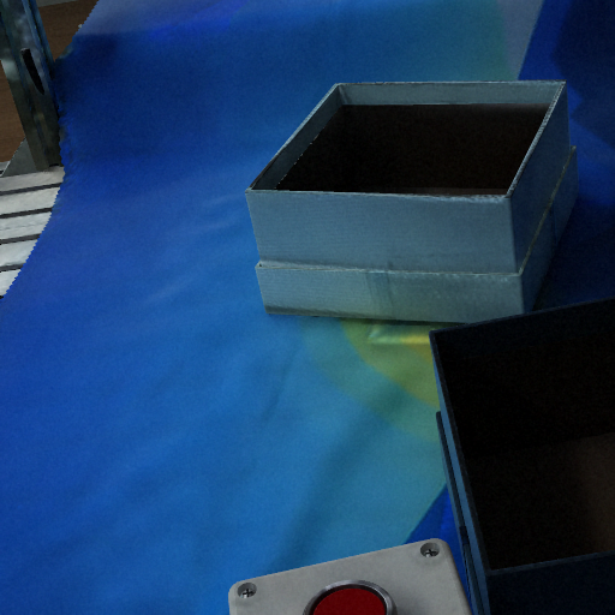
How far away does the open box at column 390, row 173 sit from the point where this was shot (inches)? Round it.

about 30 in

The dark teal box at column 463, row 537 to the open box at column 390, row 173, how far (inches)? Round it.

about 14 in

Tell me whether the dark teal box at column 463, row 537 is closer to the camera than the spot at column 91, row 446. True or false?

true

